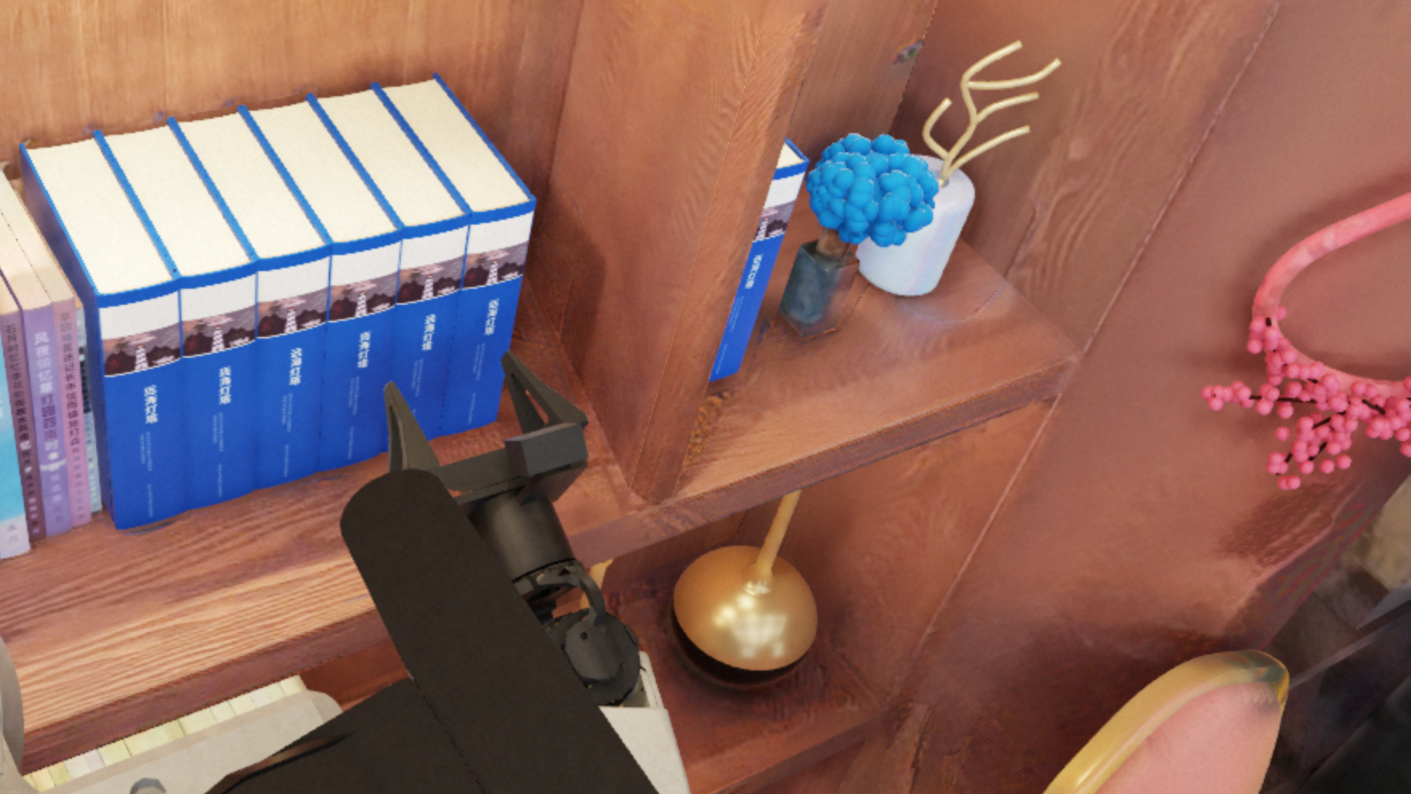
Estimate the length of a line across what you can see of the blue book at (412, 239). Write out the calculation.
Actual span ~ 20.8 cm
Edge pixels: (371, 83), (448, 370)
Apparent span = sqrt((448 - 371)**2 + (370 - 83)**2) = 297 px
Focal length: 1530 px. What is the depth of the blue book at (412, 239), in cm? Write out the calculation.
Depth = focal length * actual span / apparent span = 1530 * 20.8 / 297 = 107.2 cm
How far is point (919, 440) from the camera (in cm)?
131.5
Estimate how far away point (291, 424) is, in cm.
106.1
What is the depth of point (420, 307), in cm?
104.4
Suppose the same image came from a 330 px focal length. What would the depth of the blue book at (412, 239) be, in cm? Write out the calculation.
Depth = focal length * actual span / apparent span = 330 * 20.8 / 297 = 23.1 cm
